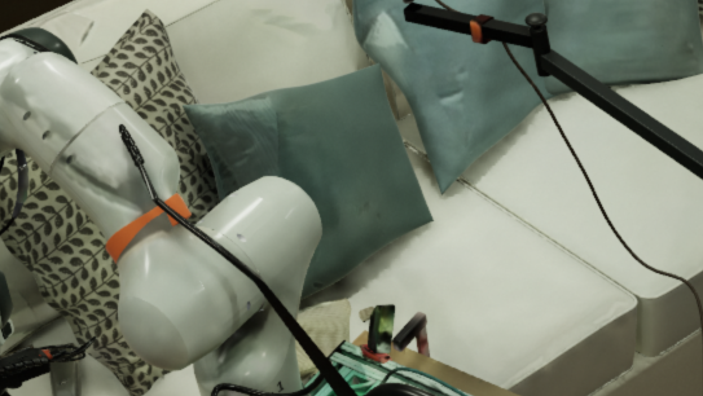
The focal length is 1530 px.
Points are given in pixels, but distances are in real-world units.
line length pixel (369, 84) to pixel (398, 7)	0.18 m.
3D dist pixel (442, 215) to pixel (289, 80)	0.37 m.
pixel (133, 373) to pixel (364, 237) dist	0.42 m.
